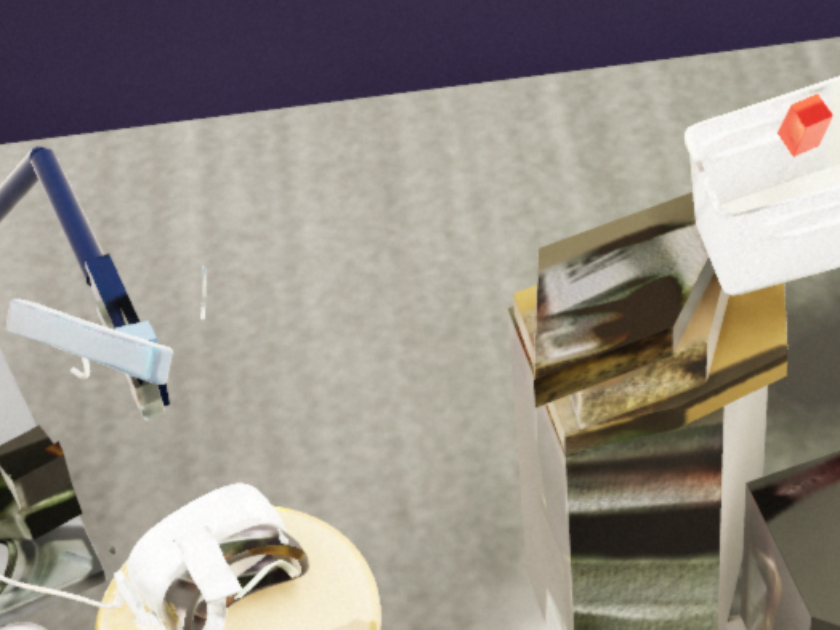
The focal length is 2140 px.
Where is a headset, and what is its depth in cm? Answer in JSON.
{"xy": [172, 574], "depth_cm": 214.4}
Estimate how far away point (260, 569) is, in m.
2.21
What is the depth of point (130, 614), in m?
2.20
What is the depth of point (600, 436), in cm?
255.0
